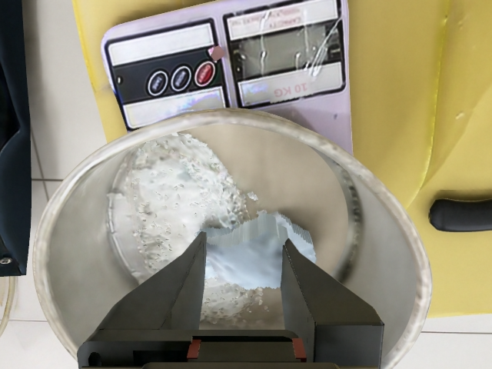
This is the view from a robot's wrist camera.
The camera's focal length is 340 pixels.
the knife lateral side vs the fingertips: right
forward fingertip travel left to the knife (cm): 8.9
